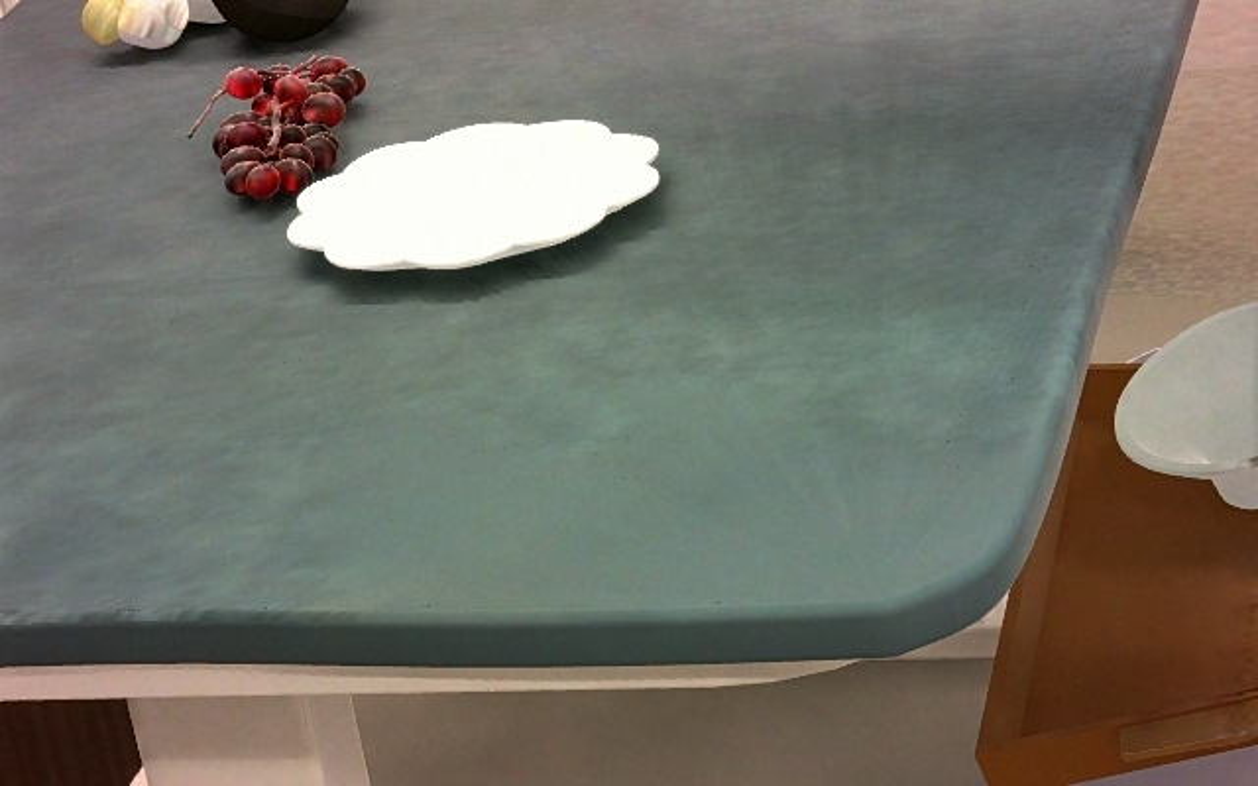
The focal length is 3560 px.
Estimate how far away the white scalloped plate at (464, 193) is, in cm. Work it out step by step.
Actual size ≈ 17.4 cm
Opposite edges: (289, 240), (658, 150)
Size in the image = √((658 - 289)² + (240 - 150)²) = 380 px
Distance from the camera = focal length · actual size / size in the image = 3560 · 17.4 / 380 = 163.0 cm
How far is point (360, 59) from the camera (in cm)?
187.6
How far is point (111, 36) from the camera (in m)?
1.926
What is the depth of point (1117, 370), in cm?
208.0
